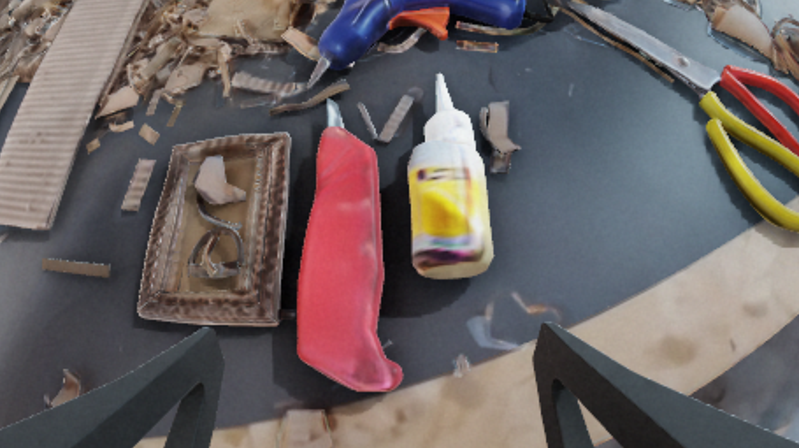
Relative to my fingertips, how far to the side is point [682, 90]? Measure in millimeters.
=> 195 to the right
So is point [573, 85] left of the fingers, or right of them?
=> right
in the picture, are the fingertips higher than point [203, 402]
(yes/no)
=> yes
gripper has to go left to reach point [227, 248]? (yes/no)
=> yes
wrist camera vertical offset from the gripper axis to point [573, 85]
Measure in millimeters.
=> 43 up
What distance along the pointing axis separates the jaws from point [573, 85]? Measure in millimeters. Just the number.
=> 159
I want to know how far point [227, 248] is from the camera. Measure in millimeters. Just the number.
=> 196
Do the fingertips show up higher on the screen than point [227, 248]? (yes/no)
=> no
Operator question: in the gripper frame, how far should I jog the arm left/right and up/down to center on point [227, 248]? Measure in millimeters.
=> 69 to the left / 26 down
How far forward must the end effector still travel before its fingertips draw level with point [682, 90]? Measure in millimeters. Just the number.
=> 154
